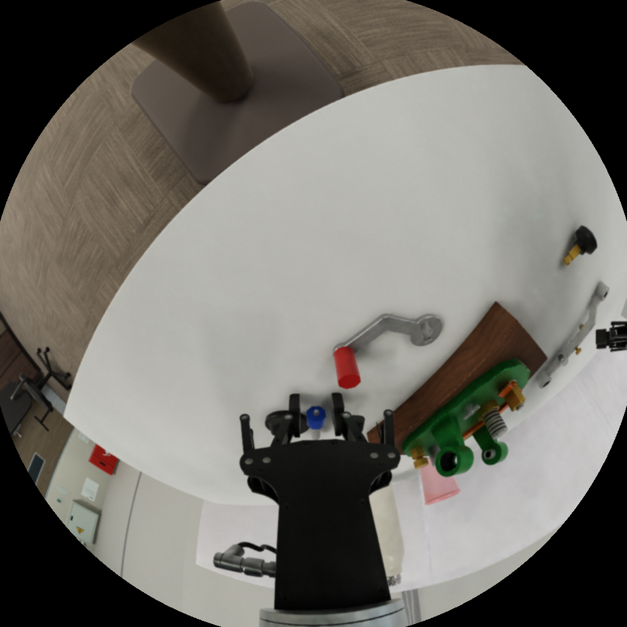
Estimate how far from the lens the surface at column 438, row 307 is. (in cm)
around 13.2 cm
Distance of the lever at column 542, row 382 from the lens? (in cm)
around 19.0 cm
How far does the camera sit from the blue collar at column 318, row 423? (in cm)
around 16.9 cm
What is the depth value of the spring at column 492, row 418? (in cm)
around 13.3 cm
